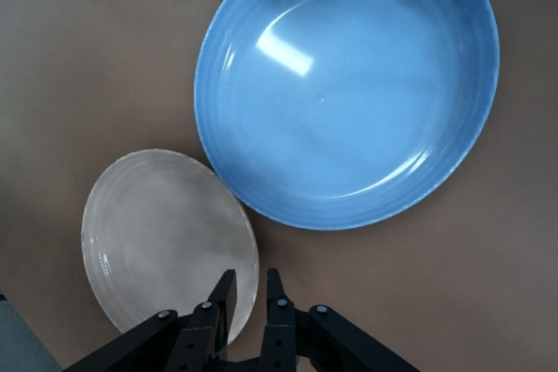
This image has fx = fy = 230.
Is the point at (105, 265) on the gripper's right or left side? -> left
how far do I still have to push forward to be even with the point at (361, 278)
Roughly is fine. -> 1in
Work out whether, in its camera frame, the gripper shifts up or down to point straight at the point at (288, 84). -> up
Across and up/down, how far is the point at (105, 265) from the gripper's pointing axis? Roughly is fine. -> left 7in; down 1in
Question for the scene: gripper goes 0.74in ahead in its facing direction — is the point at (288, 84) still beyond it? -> yes
